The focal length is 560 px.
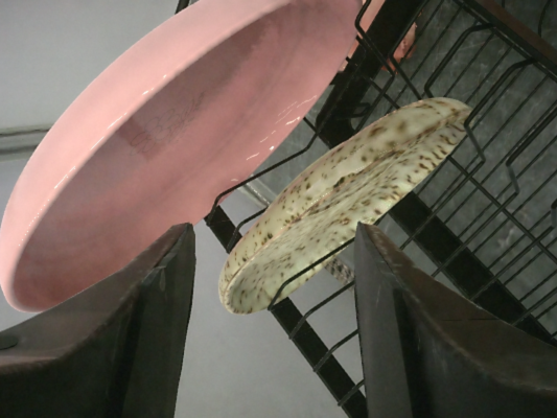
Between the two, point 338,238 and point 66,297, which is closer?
point 66,297

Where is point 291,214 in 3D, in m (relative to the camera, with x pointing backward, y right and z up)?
(-0.219, 0.005, -0.002)

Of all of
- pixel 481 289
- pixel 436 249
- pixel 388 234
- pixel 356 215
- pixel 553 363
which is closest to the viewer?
pixel 553 363

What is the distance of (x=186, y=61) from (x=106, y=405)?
10.7 centimetres

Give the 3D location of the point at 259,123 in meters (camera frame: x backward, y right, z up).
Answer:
(-0.339, -0.011, 0.051)

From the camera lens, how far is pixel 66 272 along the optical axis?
28.0cm

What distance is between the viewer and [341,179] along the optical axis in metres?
0.207

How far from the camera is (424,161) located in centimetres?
28.7

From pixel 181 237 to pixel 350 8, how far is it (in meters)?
0.161

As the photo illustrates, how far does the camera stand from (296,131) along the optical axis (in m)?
0.631

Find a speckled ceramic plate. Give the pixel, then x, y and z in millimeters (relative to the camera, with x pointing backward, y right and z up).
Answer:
(263, 261), at (-311, -8, -29)

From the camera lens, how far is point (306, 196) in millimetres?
215

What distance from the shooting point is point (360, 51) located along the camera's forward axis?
0.476 metres

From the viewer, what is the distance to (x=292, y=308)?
34.9cm

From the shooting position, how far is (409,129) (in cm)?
20.5

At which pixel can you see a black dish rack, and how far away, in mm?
(453,250), 483 mm

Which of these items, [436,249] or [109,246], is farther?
[436,249]

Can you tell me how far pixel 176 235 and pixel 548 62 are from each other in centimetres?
15.2

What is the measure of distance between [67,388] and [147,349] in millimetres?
33
